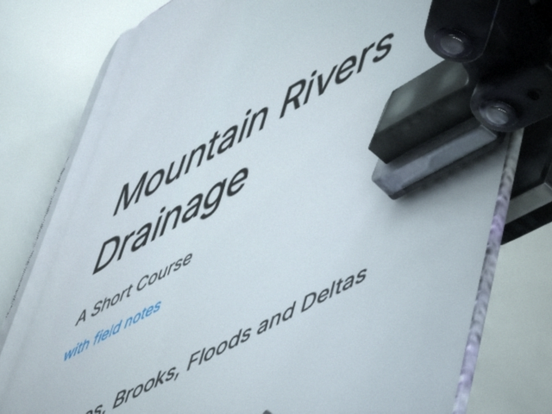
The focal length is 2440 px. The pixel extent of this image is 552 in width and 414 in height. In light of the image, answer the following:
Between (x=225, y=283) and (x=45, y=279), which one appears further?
(x=45, y=279)

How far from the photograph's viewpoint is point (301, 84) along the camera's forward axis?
58.7 centimetres

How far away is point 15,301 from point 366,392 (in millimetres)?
189

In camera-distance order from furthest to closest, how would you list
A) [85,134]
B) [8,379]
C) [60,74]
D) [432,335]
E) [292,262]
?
[60,74]
[85,134]
[8,379]
[292,262]
[432,335]

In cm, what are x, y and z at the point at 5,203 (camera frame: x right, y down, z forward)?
(-7.8, -0.1, 70.0)

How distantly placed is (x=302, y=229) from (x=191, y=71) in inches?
4.57

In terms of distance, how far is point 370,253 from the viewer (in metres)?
0.509

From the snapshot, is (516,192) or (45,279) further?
(45,279)

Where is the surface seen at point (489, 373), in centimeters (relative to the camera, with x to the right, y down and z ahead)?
(5.9, 4.6, 67.2)

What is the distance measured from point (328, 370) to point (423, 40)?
0.314ft

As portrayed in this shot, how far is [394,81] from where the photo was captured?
0.550 meters

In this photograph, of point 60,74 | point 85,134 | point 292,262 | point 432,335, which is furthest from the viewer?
point 60,74

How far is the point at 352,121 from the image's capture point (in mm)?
554

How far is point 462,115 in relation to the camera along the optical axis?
488 mm

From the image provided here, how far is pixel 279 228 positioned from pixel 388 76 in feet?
0.141

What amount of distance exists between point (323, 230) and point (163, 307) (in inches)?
2.15

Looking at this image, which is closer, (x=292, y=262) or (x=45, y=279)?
(x=292, y=262)

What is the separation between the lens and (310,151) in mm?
560

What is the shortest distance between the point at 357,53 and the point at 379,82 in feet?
0.067

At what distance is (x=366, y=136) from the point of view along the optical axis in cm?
54.3

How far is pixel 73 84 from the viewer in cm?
73.5

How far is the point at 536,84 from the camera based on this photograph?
466 millimetres

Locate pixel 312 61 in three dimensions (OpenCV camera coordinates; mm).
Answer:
(9, -35, 590)
